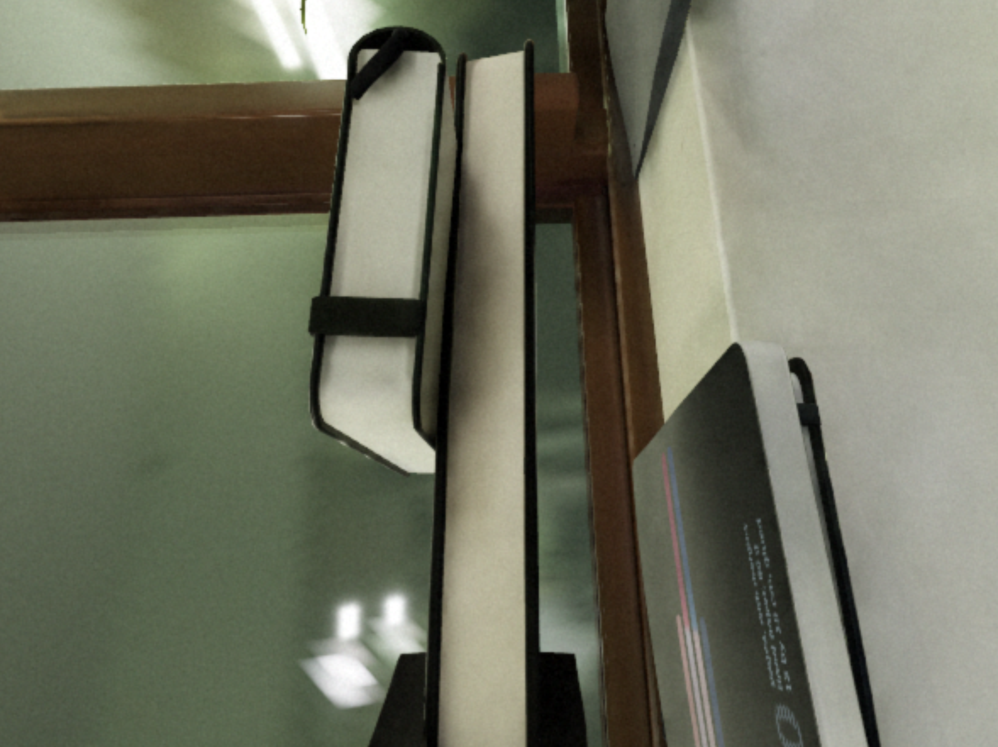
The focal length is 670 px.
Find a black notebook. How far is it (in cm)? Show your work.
Location: (383, 166)
Endpoints: (367, 457), (397, 25)
Size in the image = √((397 - 367)² + (457 - 25)²) = 433 px
True size ≈ 7.7 cm
Distance = focal length × true size / size in the image = 670 × 7.7 / 433 = 11.9 cm
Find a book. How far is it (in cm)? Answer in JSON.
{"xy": [776, 605], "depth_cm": 15.8}
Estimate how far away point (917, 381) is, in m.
0.267
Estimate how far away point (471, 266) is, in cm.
12.8
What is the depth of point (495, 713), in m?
0.098
